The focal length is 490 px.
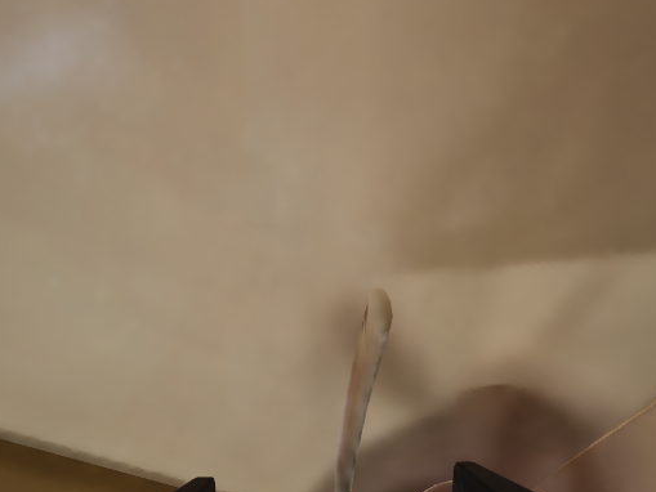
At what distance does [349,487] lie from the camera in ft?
0.245

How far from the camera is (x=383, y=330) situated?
53 mm

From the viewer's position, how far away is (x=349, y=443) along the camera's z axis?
0.221 feet

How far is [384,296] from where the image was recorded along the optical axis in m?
0.058

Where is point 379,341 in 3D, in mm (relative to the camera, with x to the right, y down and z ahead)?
(6, 11, 54)

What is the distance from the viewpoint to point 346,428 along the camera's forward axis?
2.69 inches

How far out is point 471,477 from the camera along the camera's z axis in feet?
0.207

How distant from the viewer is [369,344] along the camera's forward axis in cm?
5.6

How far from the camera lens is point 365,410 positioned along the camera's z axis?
0.205 feet

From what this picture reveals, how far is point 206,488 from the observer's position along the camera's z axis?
6.6 centimetres
